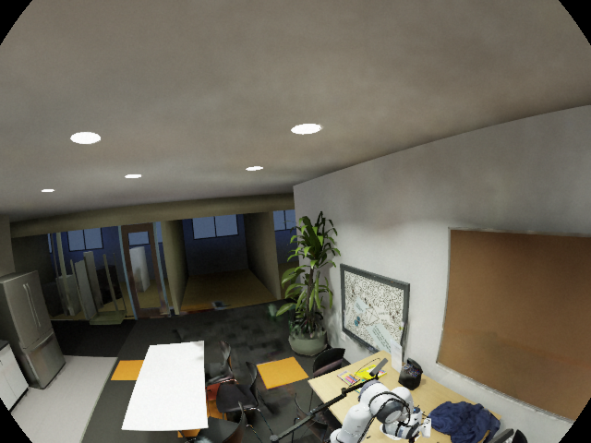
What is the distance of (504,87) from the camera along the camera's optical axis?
59.7 centimetres

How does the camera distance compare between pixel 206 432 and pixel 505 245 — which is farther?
pixel 206 432

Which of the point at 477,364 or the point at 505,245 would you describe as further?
the point at 477,364

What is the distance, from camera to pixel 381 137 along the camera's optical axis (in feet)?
4.855

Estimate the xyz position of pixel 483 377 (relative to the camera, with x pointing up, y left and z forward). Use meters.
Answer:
(-1.171, -1.406, 1.095)

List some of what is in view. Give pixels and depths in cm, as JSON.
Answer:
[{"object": "navy blue cloth", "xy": [460, 424], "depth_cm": 92.0}, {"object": "sign", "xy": [396, 360], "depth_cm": 183.6}, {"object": "chair", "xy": [249, 400], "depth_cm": 194.6}, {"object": "black pen container", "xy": [408, 374], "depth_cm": 154.7}]

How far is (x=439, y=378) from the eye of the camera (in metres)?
1.514

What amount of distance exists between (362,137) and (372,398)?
1487 mm

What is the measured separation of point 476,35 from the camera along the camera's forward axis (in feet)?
1.232

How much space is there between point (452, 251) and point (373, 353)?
1621 mm

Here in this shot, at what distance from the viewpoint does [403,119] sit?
1.132 metres

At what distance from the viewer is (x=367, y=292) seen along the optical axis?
2510 millimetres

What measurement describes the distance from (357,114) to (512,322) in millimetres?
1618

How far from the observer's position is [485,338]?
3.795ft

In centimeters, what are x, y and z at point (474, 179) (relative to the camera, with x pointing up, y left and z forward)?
(28.5, -121.0, 127.1)

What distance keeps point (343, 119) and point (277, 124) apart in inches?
13.58

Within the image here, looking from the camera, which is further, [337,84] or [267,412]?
[267,412]

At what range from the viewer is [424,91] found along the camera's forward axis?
30.96 inches
